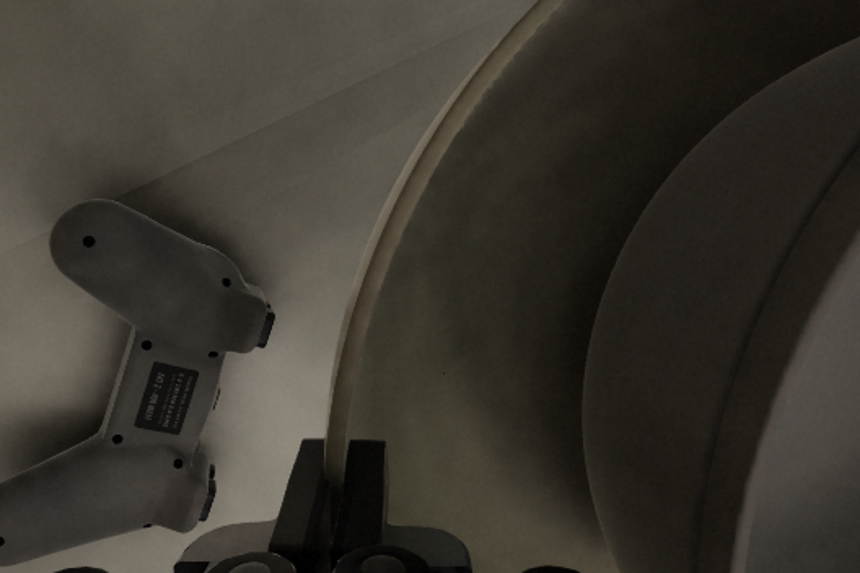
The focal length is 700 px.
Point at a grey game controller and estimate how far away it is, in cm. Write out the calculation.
Location: (204, 318)
Edge pixels: (83, 544), (175, 231)
Apparent size = √((175 − 83)² + (544 − 231)²) = 326 px
Physical size ≈ 13.3 cm
Distance from the camera = focal length × physical size / apparent size = 700 × 13.3 / 326 = 28.6 cm
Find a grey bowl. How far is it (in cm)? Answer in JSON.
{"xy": [704, 262], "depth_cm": 11.2}
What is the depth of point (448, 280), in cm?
15.8
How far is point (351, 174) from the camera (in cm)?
32.8
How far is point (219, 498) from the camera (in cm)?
34.0
